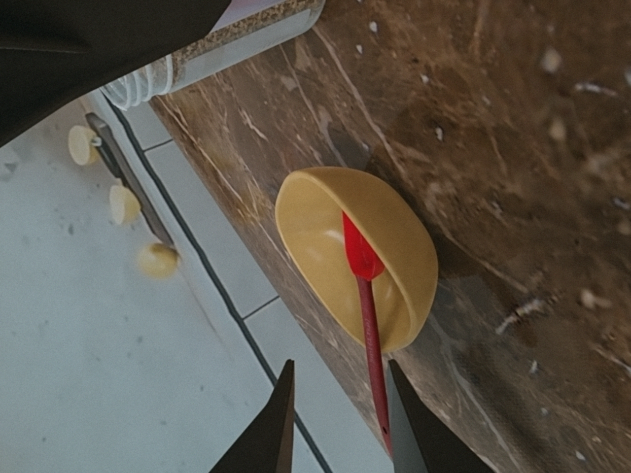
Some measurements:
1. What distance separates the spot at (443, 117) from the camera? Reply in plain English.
18.7 cm.
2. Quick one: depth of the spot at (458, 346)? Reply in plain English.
I'd estimate 26.8 cm.
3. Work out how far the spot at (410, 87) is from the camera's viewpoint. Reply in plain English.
Somewhere near 19.3 cm.
